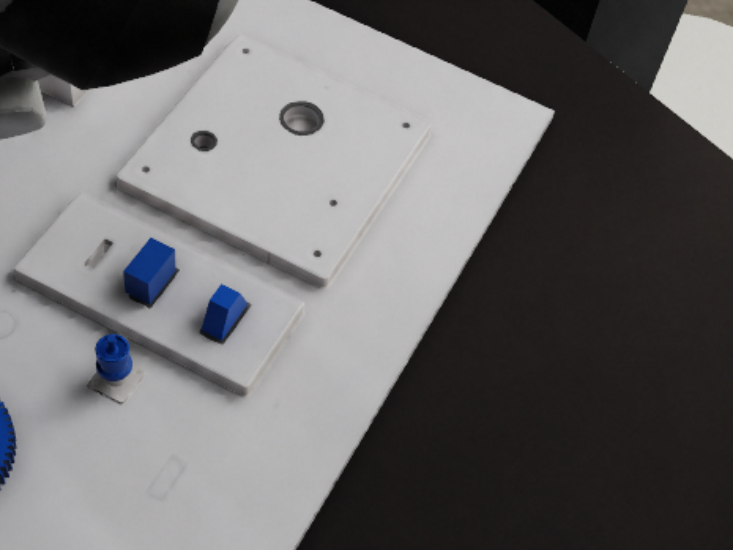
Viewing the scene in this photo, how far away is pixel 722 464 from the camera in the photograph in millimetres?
550

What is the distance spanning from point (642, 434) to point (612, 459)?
0.065 feet

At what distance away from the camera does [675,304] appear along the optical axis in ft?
1.954

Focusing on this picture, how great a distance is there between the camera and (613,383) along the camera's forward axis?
56.7cm

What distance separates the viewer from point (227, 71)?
630 mm

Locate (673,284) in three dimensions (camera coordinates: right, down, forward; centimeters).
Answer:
(14.7, 0.5, 60.2)

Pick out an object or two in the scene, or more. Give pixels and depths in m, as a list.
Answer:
- small blue block (218, 323): 0.537 m

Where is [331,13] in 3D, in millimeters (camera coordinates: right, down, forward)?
(-18, -138, 672)

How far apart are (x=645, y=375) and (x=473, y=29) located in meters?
0.223

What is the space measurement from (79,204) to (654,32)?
0.555 meters

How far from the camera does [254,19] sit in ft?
2.178

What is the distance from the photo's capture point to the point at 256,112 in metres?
0.617

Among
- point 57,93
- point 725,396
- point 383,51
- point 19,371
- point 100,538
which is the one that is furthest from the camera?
point 383,51

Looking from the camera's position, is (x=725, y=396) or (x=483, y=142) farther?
(x=483, y=142)

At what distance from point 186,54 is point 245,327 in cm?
20.4

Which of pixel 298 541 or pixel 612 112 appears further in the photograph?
pixel 612 112

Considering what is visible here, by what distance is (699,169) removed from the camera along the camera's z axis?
64.6 centimetres

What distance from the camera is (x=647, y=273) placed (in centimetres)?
60.4
